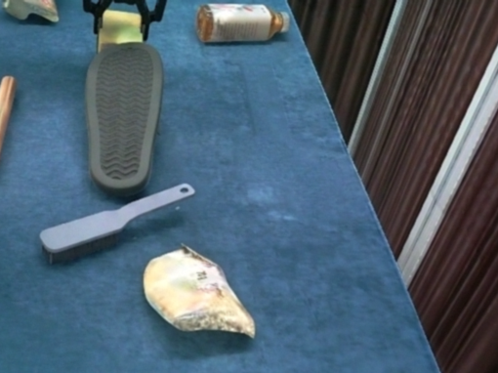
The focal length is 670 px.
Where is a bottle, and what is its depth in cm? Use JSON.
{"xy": [236, 20], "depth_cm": 126.2}
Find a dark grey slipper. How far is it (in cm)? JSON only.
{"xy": [139, 83], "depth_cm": 98.1}
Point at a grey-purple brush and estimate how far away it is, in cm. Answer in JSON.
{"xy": [95, 226], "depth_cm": 82.4}
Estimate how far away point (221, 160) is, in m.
1.012
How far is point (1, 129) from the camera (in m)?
0.952
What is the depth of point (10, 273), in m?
0.785
